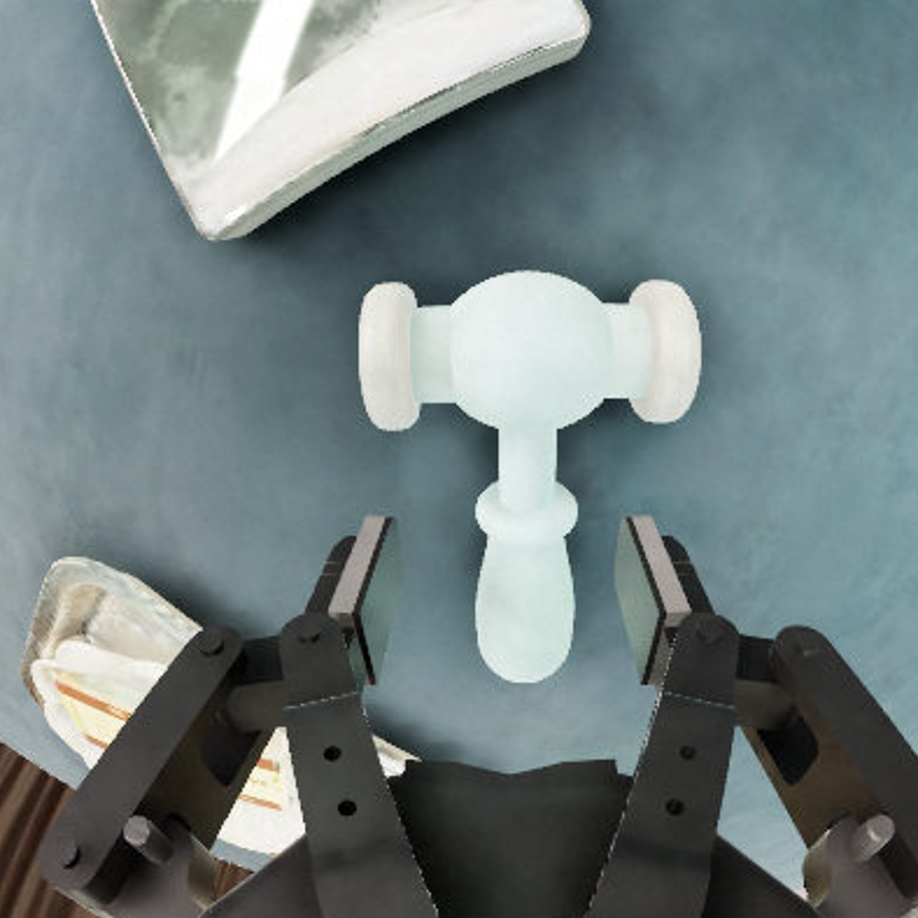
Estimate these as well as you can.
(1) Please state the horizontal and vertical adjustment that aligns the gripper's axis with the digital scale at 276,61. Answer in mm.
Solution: 52 mm to the left / 119 mm up
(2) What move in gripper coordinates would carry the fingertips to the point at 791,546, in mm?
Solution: 100 mm to the right / 24 mm down / 29 mm forward
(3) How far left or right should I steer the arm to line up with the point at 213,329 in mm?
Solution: 84 mm to the left
